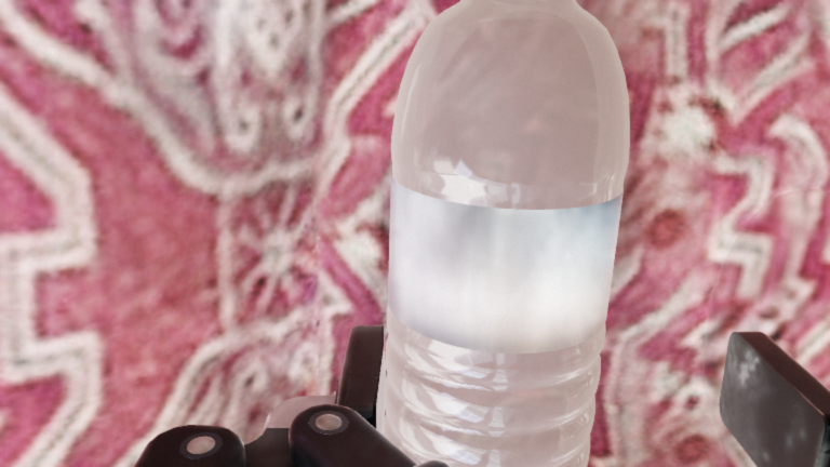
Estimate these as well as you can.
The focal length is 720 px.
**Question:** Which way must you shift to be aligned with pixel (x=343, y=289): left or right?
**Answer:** left

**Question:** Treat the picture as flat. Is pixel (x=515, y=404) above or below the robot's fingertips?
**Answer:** below

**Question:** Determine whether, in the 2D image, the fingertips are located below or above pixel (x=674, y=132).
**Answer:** below

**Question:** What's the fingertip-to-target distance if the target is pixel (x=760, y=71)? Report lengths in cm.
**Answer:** 10.6 centimetres

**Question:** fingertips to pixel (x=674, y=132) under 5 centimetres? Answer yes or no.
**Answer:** no

